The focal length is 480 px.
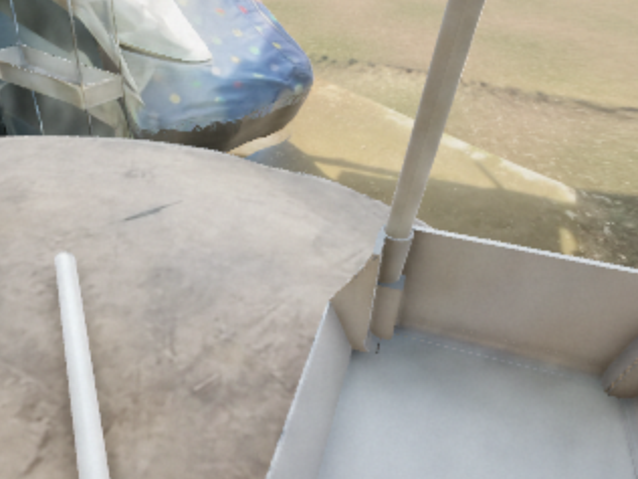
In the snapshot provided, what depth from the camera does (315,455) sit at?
0.226 metres

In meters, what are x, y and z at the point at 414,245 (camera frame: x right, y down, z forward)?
(0.051, 0.011, 0.299)

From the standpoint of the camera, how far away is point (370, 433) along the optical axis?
0.250m

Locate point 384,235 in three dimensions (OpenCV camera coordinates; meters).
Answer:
(0.032, 0.005, 0.286)

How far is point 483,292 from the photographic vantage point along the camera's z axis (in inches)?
11.93

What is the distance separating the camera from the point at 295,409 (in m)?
0.221

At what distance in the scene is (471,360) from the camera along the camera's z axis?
1.008ft

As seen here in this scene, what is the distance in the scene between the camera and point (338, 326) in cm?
29.0

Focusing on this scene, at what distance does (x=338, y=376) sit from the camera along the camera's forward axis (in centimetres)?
27.3

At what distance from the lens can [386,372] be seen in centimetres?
28.8

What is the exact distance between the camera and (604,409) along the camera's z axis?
0.950 ft
